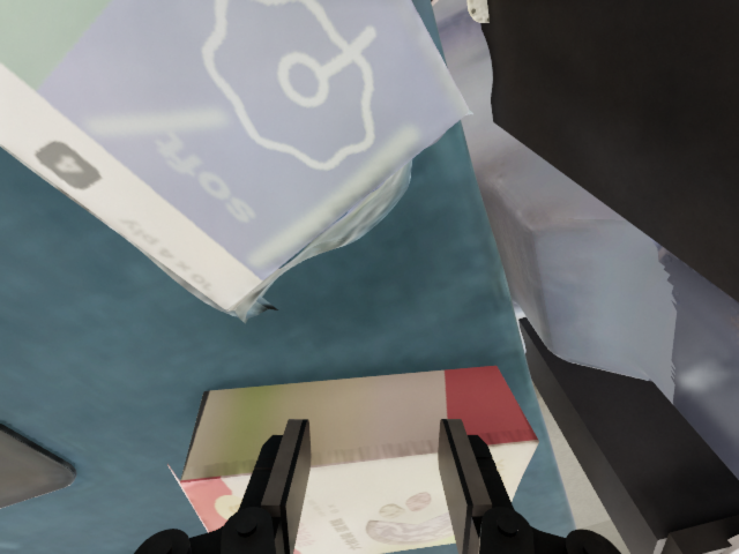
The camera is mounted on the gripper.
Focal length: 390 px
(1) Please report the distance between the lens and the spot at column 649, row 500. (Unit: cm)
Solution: 45.0 cm
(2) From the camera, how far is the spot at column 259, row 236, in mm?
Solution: 90 mm
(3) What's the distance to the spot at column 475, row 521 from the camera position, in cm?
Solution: 10.4 cm
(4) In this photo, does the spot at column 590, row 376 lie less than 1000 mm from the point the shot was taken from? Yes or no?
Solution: yes
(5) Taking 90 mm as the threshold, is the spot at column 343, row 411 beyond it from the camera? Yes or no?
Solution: yes
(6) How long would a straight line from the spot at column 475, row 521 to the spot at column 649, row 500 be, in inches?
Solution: 19.3 in
